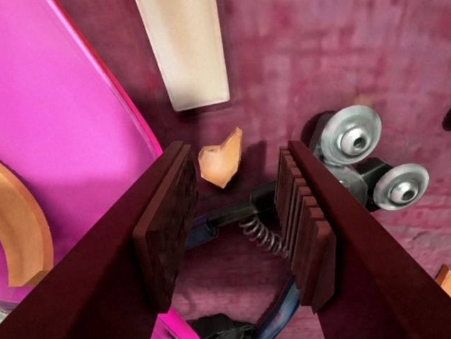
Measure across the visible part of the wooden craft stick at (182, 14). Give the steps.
Real span ≈ 2.5 cm
Endpoints: (142, 20), (217, 9)
Apparent span = √((217 - 142)² + (20 - 9)²) = 76 px
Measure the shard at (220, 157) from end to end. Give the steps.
Real span ≈ 2.7 cm
Endpoints: (204, 179), (242, 131)
Apparent span = √((242 - 204)² + (179 - 131)²) = 61 px
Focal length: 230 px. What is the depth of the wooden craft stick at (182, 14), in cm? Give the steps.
Distance = focal length · real span / apparent span = 230 · 2.5 / 76 = 7.6 cm
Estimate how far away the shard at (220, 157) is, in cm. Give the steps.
Distance = focal length · real span / apparent span = 230 · 2.7 / 61 = 10.2 cm
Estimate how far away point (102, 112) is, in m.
0.094
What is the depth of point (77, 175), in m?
0.108
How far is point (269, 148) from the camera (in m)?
0.105
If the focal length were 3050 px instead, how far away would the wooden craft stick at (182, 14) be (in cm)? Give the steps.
Distance = focal length · real span / apparent span = 3050 · 2.5 / 76 = 100.3 cm
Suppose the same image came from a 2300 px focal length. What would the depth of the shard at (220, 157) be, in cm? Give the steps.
Distance = focal length · real span / apparent span = 2300 · 2.7 / 61 = 101.8 cm
